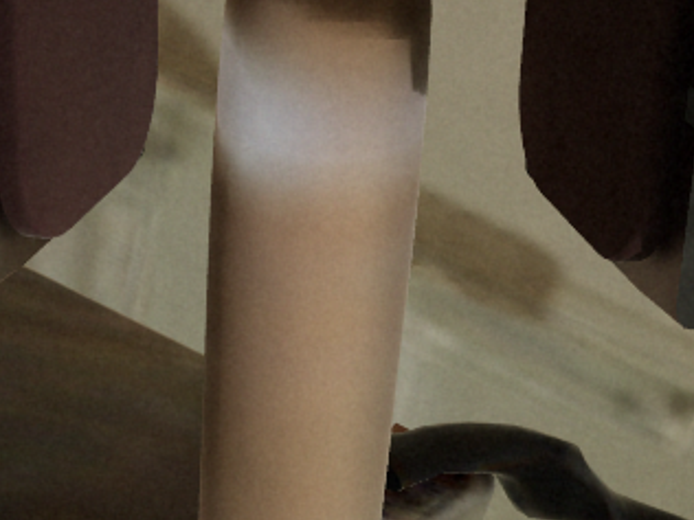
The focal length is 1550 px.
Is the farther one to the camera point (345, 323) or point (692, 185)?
point (345, 323)

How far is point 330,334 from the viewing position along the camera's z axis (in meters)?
0.149

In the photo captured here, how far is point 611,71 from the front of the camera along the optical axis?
0.117 m

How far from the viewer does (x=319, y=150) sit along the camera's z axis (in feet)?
0.452

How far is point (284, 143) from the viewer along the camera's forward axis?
0.138 meters

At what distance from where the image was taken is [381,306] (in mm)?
150

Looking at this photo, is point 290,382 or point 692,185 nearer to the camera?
point 692,185

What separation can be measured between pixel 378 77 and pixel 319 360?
3.0cm

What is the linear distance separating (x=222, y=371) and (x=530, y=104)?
42mm

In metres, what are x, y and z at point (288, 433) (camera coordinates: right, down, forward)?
(-0.006, 0.017, 0.155)

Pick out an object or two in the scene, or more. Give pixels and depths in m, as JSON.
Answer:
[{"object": "wooden spatula", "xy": [337, 255], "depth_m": 0.144}]

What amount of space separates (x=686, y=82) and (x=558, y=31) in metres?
0.022

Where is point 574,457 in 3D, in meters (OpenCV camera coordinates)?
(0.041, 0.036, 0.282)

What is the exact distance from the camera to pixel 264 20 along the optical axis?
133 mm

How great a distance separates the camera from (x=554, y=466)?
0.912 feet

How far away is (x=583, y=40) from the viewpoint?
0.403ft
